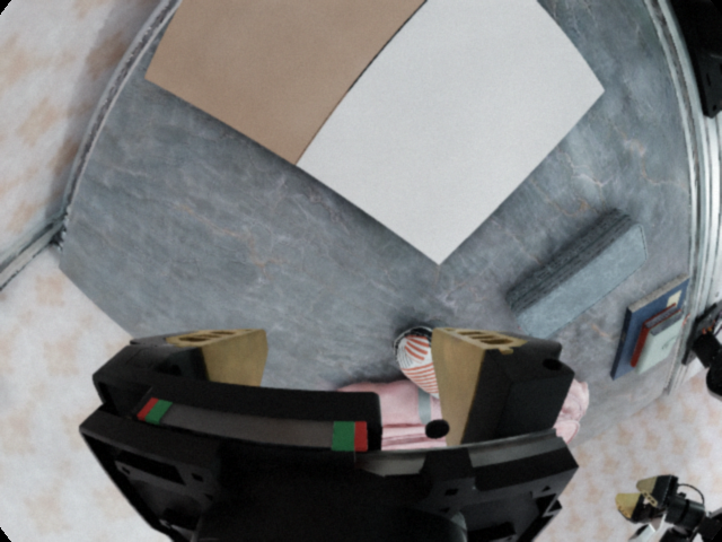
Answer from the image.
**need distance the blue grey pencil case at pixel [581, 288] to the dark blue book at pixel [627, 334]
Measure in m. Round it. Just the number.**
0.20

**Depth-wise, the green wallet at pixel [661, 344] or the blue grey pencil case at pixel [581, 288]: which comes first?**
blue grey pencil case

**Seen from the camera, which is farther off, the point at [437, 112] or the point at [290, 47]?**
point at [437, 112]

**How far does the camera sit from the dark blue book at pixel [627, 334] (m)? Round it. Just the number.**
0.31

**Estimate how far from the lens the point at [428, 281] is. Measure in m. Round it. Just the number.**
0.28

